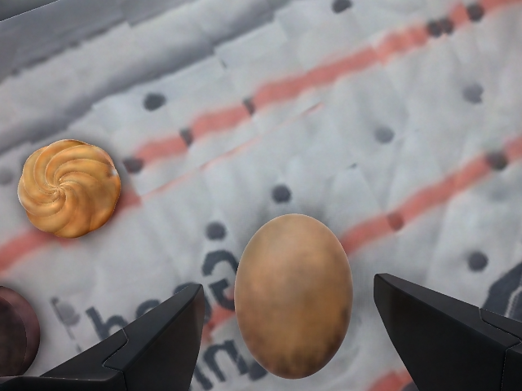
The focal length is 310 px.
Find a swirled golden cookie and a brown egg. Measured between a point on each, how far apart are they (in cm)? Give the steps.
Swirled golden cookie: pixel (78, 175), depth ≈ 12.9 cm
Brown egg: pixel (286, 324), depth ≈ 9.5 cm
Offset in the image plane ≈ 9.7 cm
Depth offset = 12.9 - 9.5 = 3.4 cm
Total distance = sqrt(offset in the image plane^2 + depth offset^2) = sqrt(9.7^2 + 3.4^2) = 10.3 cm
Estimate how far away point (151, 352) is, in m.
0.065
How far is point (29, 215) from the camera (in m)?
0.134
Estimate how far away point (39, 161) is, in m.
0.130
